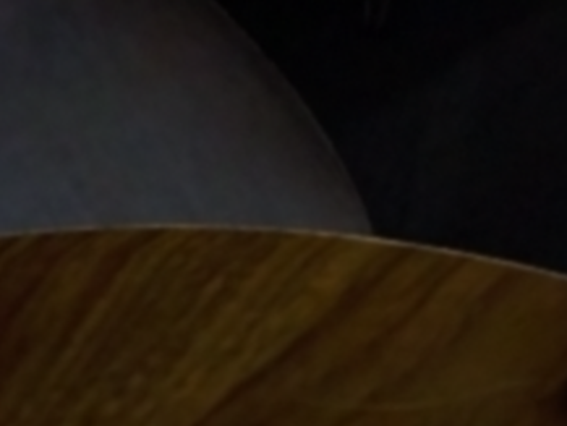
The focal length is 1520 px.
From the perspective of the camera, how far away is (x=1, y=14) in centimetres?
134.5

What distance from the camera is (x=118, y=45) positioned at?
1311 millimetres

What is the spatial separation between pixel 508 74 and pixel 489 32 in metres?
0.06

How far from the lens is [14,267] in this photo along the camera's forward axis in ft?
1.35

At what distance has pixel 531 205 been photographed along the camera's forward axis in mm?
1585

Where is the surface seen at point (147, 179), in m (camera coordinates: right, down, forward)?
(-0.108, -0.027, 1.229)

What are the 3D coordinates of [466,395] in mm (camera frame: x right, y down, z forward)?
(44, 44, 365)

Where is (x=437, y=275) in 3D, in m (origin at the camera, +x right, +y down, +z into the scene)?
(0.039, 0.016, 0.384)

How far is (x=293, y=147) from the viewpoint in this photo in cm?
124.8

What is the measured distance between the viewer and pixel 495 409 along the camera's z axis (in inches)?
14.22

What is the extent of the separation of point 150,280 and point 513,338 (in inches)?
3.82

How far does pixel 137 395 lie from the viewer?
38.4cm

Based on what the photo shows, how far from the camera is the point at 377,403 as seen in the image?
369 mm

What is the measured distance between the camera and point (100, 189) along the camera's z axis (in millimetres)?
1227
